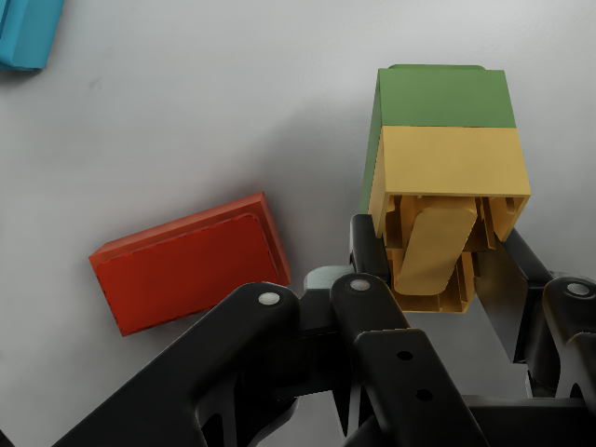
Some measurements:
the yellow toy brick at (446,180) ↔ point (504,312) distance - 4 centimetres
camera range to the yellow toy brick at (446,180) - 13 centimetres
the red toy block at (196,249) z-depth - 20 centimetres
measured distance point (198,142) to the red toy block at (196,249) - 4 centimetres
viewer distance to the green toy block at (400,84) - 15 centimetres
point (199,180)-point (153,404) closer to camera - Point (153,404)
